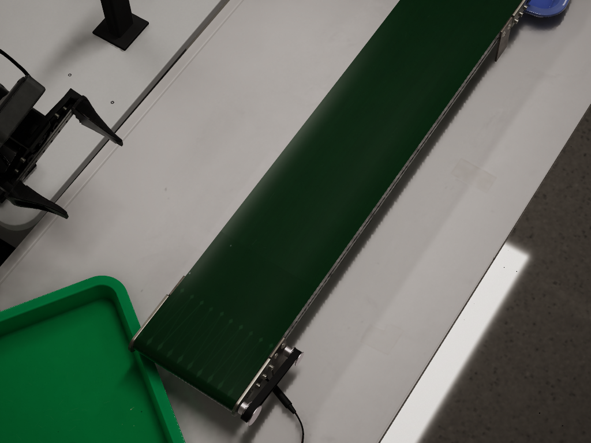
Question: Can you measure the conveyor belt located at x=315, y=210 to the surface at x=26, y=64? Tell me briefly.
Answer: Roughly 1.7 ft in a straight line.

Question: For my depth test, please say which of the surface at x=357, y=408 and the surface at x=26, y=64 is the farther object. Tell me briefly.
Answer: Farther: the surface at x=26, y=64

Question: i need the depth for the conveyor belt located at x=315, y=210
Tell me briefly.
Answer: Estimated at 4.5 ft.

